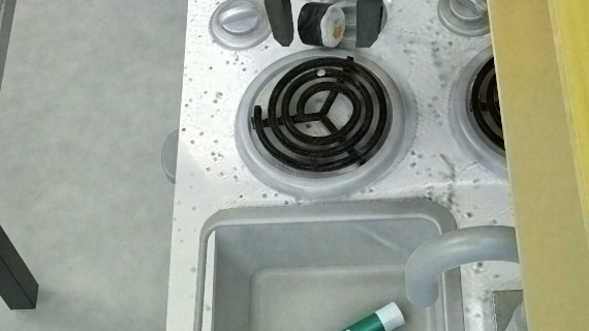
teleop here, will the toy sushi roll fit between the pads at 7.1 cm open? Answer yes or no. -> yes
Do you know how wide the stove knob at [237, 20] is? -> About 3.6 cm.
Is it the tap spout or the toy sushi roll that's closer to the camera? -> The tap spout is closer to the camera.
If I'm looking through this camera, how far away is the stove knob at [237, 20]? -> That's 98.3 cm.
